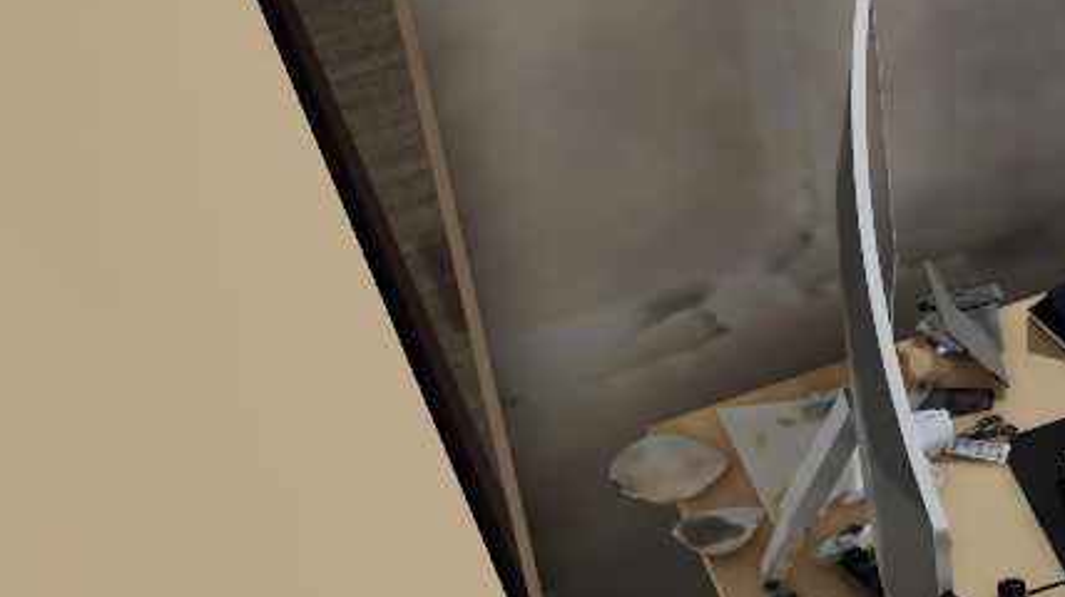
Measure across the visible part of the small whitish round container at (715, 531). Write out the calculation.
Actual size ≈ 8.6 cm
Opposite edges: (671, 531), (753, 531)
Size in pixels = 753 - 671 = 82 px
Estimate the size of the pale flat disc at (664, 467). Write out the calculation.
Actual size ≈ 12.5 cm
Opposite edges: (610, 467), (725, 467)
Size in pixels = 725 - 610 = 115 px
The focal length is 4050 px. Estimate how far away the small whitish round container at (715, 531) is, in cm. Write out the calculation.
Distance from the camera = focal length · actual size / size in pixels = 4050 · 8.6 / 82 = 424.8 cm
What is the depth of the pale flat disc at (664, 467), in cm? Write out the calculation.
Distance from the camera = focal length · actual size / size in pixels = 4050 · 12.5 / 115 = 440.2 cm
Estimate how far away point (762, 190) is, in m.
4.365
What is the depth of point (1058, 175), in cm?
451.9
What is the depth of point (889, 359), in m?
3.738
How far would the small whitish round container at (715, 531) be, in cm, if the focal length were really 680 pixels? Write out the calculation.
Distance from the camera = focal length · actual size / size in pixels = 680 · 8.6 / 82 = 71.3 cm
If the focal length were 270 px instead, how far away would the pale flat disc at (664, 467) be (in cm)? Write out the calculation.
Distance from the camera = focal length · actual size / size in pixels = 270 · 12.5 / 115 = 29.3 cm
